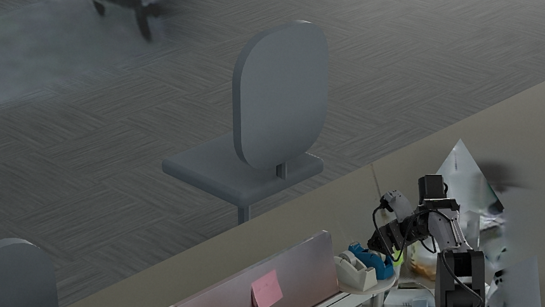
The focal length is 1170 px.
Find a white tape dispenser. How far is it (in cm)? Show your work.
Pixel: (363, 283)
Endpoints: (349, 285), (360, 260)
Apparent size = sqrt((360 - 349)^2 + (285 - 260)^2) = 27 px
True size: about 6.5 cm
Distance = focal length * true size / apparent size = 1170 * 6.5 / 27 = 281.7 cm
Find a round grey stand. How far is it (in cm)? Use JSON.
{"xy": [382, 284], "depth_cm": 279.6}
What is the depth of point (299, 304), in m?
2.703
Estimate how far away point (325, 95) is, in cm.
425.7
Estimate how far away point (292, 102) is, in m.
4.145
